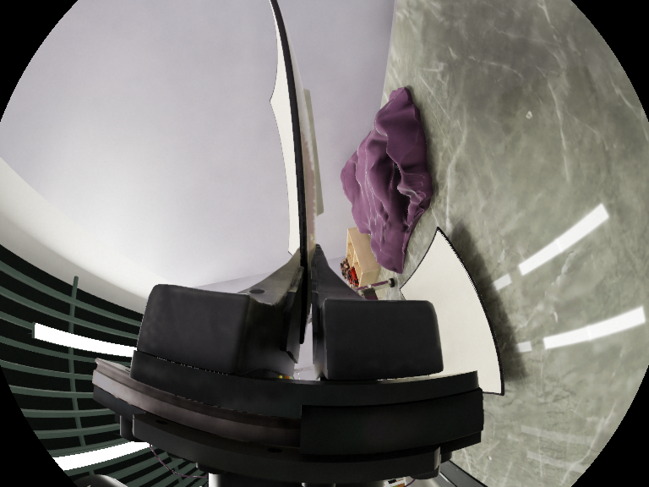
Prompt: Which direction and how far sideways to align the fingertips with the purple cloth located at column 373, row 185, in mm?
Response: Just about 81 mm right.

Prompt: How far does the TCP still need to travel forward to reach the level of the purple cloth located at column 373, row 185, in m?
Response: 0.204 m more.

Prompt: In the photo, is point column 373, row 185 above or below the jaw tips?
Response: Point column 373, row 185 appears above the jaw tips in the photo.

